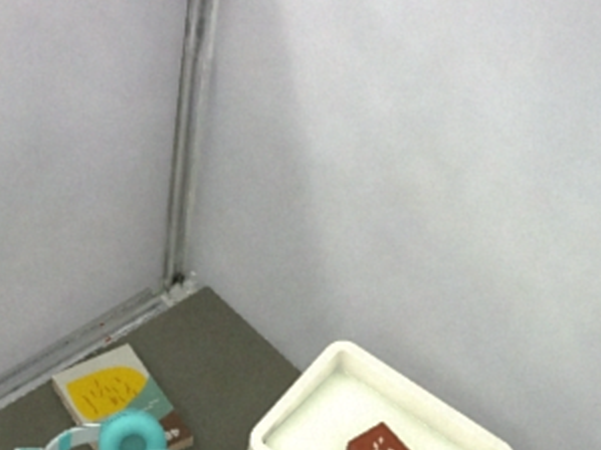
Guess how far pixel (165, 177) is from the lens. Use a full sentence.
The distance between the lens and pixel (165, 177) is 1.97 m.

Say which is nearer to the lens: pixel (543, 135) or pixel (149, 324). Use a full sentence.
Weighing pixel (543, 135) against pixel (149, 324) for camera distance, the nearer is pixel (543, 135).

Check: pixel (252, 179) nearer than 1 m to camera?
No

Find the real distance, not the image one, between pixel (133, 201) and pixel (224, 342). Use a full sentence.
The estimated distance from pixel (224, 342) to pixel (133, 201) is 0.26 m.

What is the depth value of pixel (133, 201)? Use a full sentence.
Pixel (133, 201) has a depth from the camera of 1.95 m.

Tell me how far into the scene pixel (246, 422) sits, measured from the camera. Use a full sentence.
From where the picture was taken, pixel (246, 422) is about 1.92 m away.

